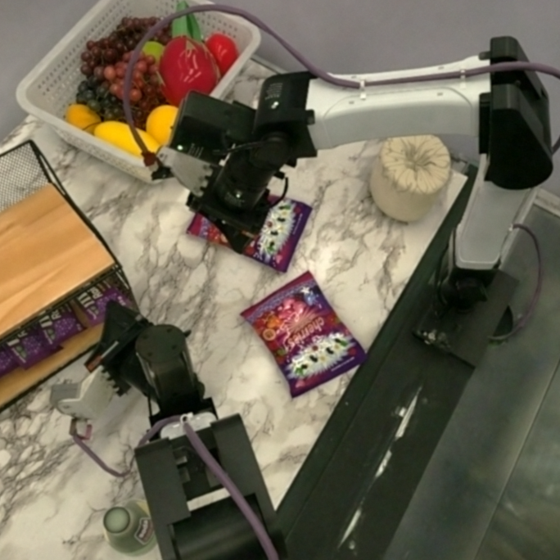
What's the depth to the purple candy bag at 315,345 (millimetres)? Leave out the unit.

901

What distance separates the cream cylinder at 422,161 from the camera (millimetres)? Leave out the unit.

983

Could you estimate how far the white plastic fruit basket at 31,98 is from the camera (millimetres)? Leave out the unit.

987

